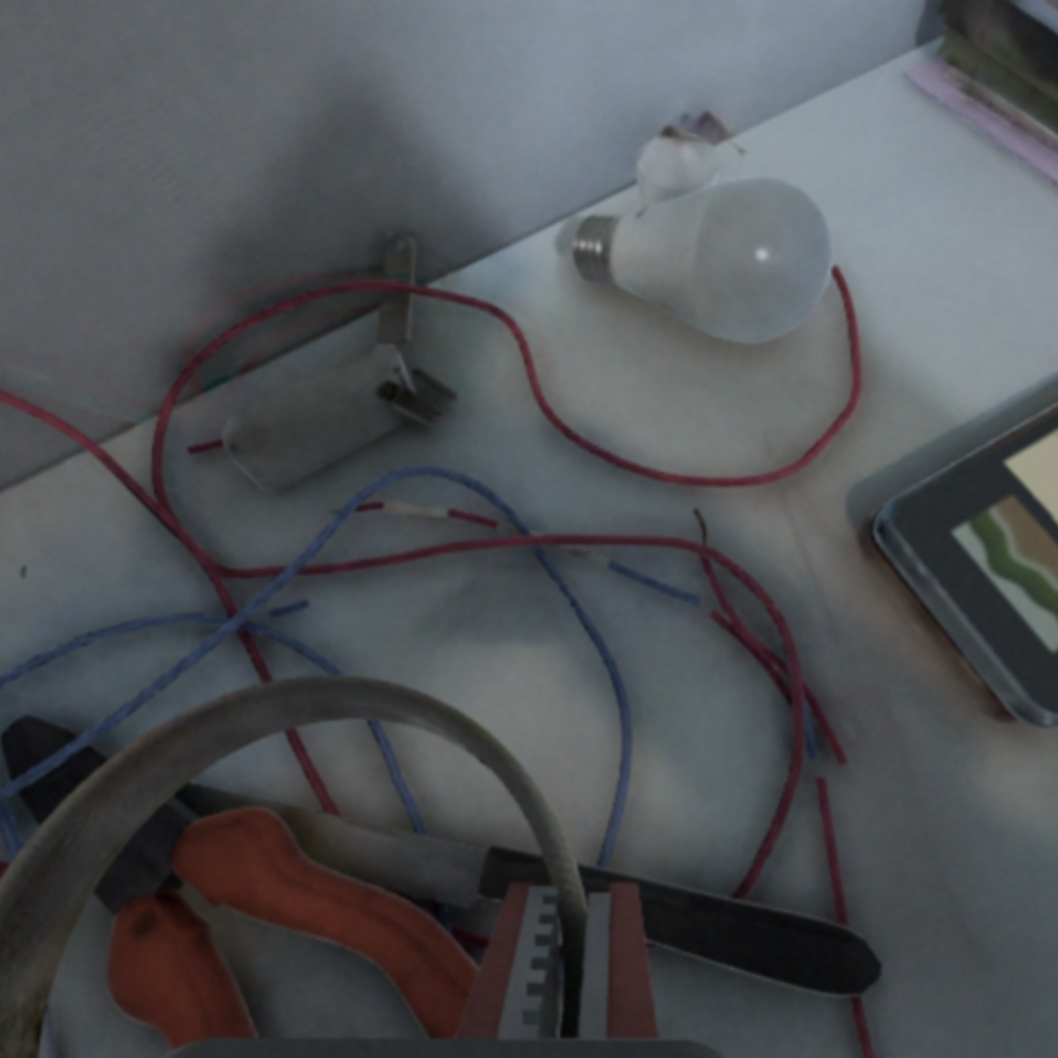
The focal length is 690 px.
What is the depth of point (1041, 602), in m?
0.211
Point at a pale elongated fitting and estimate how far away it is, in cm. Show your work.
Location: (333, 426)
Opposite edges: (222, 436), (400, 361)
Apparent size = √((400 - 222)² + (436 - 361)²) = 193 px
Physical size ≈ 6.2 cm
Depth = focal length · physical size / apparent size = 690 · 6.2 / 193 = 22.2 cm
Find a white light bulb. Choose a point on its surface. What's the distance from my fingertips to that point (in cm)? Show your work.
Where the fingertips would meet: pixel (573, 949), depth ≈ 9.9 cm
White light bulb: pixel (675, 252), depth ≈ 24.1 cm
Forward = object depth - fingertip depth = 24.1 - 9.9 = 14.2 cm
Right of the fingertips ≈ 2.6 cm
Down from the fingertips ≈ -15.6 cm
Straight-line distance = √(forward² + right² + down²) = √(14.2² + 2.6² + (-15.6)²) = 21.3 cm
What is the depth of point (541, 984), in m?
0.079
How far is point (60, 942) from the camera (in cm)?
10.4
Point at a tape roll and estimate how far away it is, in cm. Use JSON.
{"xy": [12, 962], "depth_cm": 9.5}
